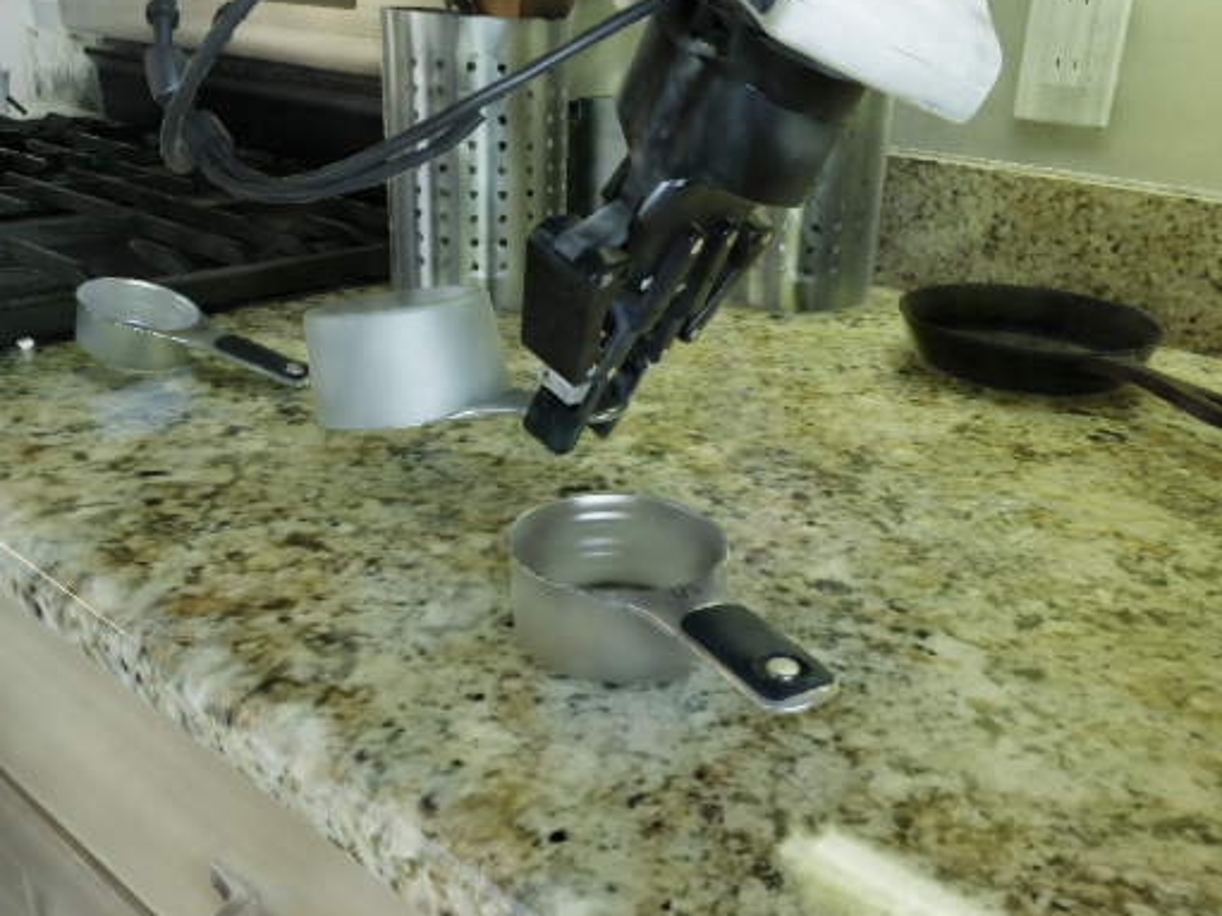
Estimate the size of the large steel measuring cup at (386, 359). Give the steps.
Actual span ≈ 8.0 cm
Edges: (308, 367), (504, 349)
Span in pixels = sqrt((504 - 308)^2 + (367 - 349)^2) = 197 px
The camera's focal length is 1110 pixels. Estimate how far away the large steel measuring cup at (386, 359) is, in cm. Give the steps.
Distance = focal length * actual span / span in pixels = 1110 * 8.0 / 197 = 45.1 cm
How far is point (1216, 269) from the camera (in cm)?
72.2
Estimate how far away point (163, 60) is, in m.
0.361
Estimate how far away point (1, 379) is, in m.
0.564
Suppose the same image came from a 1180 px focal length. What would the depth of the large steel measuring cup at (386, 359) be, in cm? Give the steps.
Distance = focal length * actual span / span in pixels = 1180 * 8.0 / 197 = 47.9 cm
